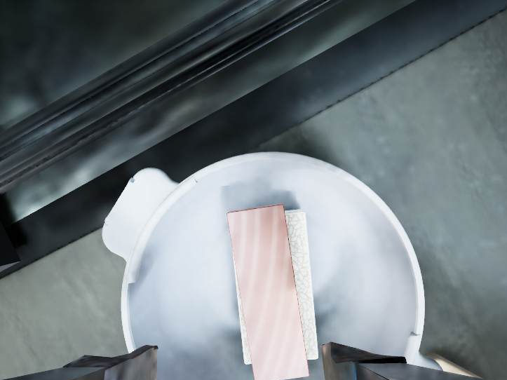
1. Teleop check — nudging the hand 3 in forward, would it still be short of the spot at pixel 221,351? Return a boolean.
false
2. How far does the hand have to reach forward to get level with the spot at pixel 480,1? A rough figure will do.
approx. 3 in
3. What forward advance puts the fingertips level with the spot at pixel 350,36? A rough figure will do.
approx. 3 in
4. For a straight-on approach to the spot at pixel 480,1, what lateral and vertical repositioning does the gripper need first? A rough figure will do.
5 in right, 6 in up
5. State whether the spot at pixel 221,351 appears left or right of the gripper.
left
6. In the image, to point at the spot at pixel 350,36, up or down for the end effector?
up
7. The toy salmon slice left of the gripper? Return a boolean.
false
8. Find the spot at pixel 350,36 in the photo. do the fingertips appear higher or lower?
lower
